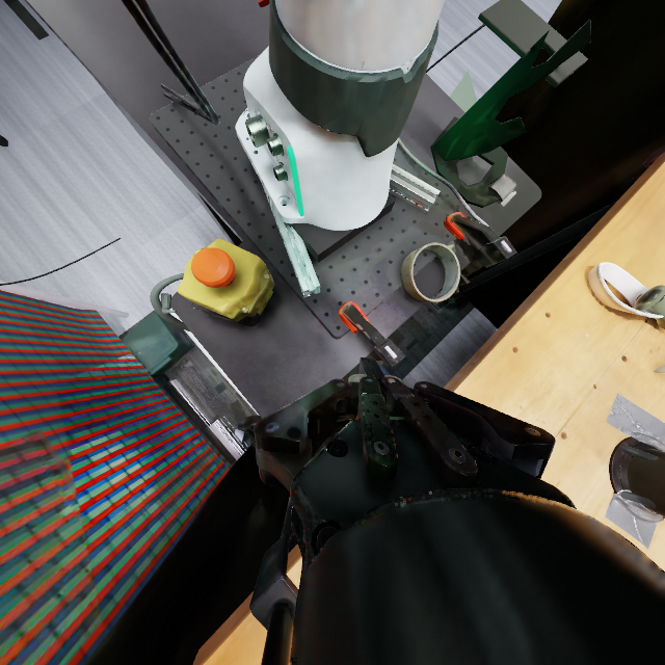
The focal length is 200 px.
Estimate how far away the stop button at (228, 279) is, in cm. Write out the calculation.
Physical size: about 9.0 cm
Endpoints: (212, 315), (243, 249)
Size in pixels = sqrt((243 - 212)^2 + (315 - 249)^2) = 73 px
Distance from the camera = focal length * physical size / size in pixels = 200 * 9.0 / 73 = 24.7 cm
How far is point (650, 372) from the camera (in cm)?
30.4
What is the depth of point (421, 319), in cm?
119.7
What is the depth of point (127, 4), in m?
0.109
